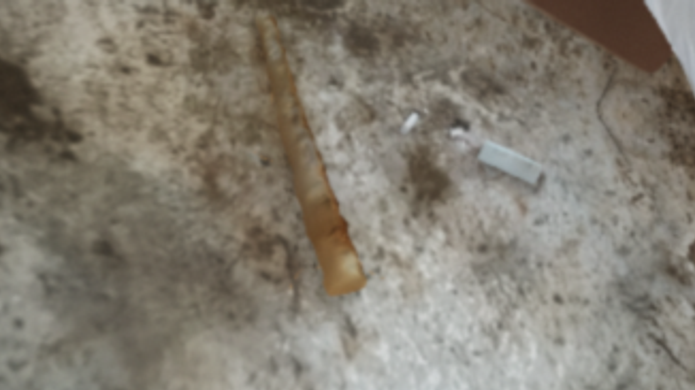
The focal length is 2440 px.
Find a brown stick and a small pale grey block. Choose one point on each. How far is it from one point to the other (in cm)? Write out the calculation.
Brown stick: pixel (295, 128), depth ≈ 198.5 cm
Small pale grey block: pixel (508, 160), depth ≈ 206.5 cm
Difference in the image plane ≈ 17.9 cm
Depth difference = 206.5 - 198.5 = 8.0 cm
Straight-line distance = sqrt(difference in the image plane^2 + depth difference^2) = sqrt(17.9^2 + 8.0^2) = 19.6 cm
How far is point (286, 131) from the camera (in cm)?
198.7
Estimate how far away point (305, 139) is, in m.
1.98
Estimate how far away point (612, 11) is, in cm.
219.1
